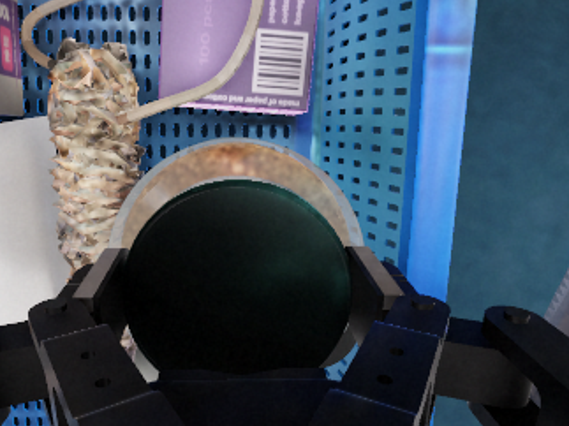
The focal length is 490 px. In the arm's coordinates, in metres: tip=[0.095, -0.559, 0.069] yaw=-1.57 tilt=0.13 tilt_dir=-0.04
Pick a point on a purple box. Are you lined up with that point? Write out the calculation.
Purple box: pixel (212, 9)
Spot straight below the gripper: (235, 257)
Offset right in the image ≈ -0.009 m
Offset up in the image ≈ 0.097 m
Image right, in the arm's axes = (cos(yaw), sin(yaw)) = (cos(-1.57), sin(-1.57)) = (0.001, -1.000)
Image up, in the arm's axes = (-sin(yaw), cos(yaw)) = (1.000, 0.001)
Move = offset right × image right + offset up × image up = -0.009 × (0.001, -1.000) + 0.097 × (1.000, 0.001) = (0.097, 0.009) m
Target = tip + move = (0.095, -0.559) + (0.097, 0.009) = (0.192, -0.550) m
Length of the move = √(0.097² + 0.009²) = 0.097 m
Lined up (within 0.02 m)? 0.097 ≥ 0.02, so no
